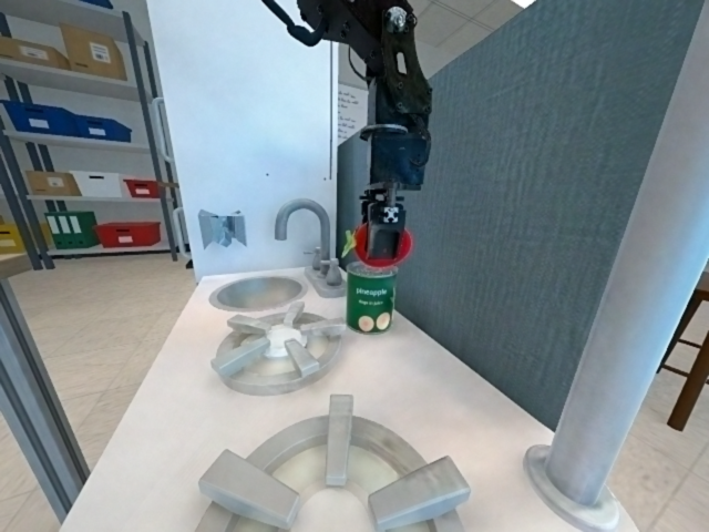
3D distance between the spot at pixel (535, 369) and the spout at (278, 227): 373 millimeters.
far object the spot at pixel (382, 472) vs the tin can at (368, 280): The tin can at (368, 280).
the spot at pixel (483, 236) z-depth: 222 millimeters.
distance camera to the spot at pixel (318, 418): 165 millimeters.
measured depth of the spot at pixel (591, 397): 115 millimeters.
